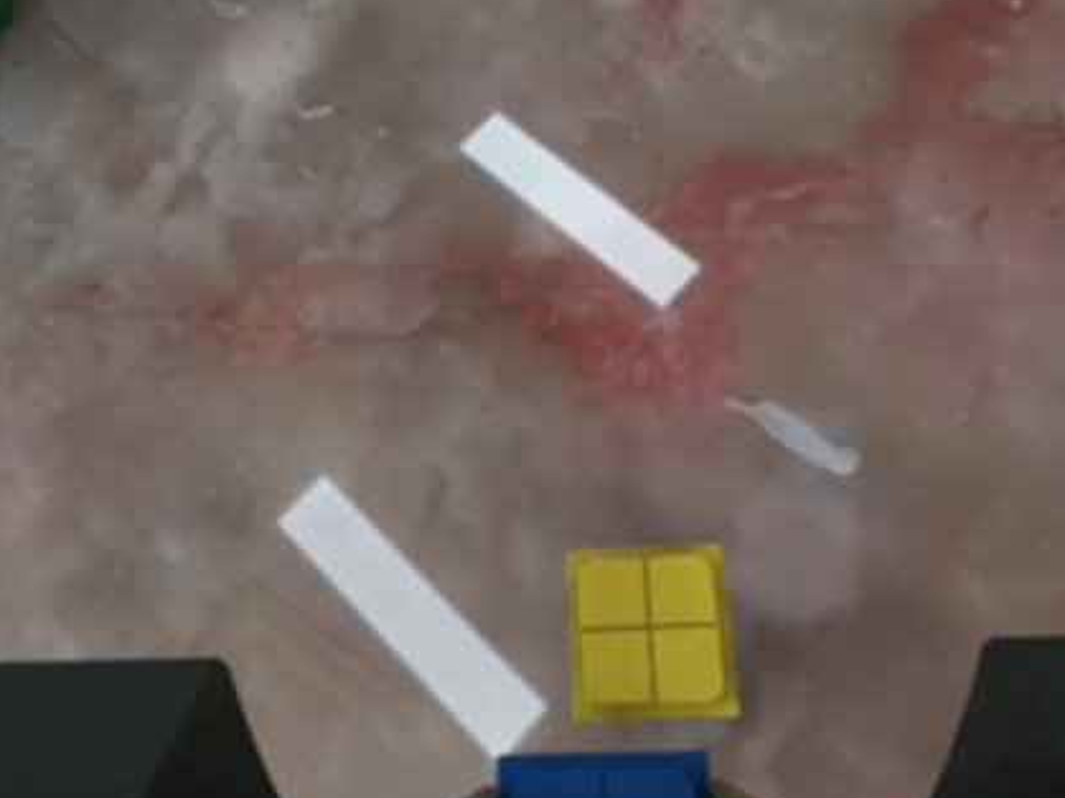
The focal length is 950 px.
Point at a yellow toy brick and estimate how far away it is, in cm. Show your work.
Position in the image: (639, 644)
Endpoints: (569, 636), (729, 629)
Size in the image = sqrt((729 - 569)**2 + (636 - 629)**2) = 160 px
Real size ~ 3.1 cm
Depth = focal length * real size / size in the image = 950 * 3.1 / 160 = 18.4 cm
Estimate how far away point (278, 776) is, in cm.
26.9
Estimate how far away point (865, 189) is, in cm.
33.5
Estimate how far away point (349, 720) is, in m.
0.27
